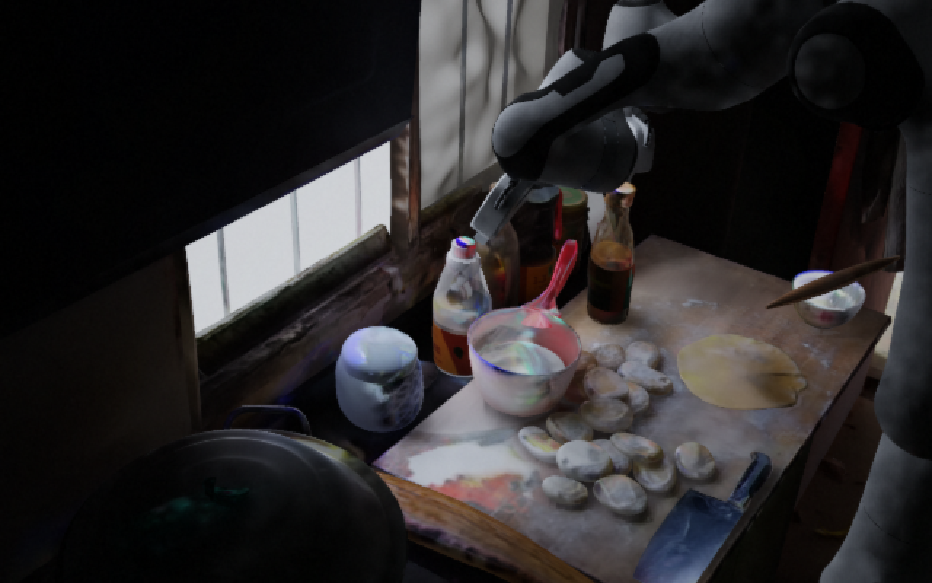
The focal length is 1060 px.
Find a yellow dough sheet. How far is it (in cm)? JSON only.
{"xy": [728, 384], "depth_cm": 158.9}
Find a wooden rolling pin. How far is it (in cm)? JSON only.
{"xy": [819, 286], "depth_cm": 168.6}
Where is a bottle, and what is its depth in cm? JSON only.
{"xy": [462, 270], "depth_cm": 151.9}
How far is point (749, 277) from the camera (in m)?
1.856
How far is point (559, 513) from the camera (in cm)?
134.8
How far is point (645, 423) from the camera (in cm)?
150.7
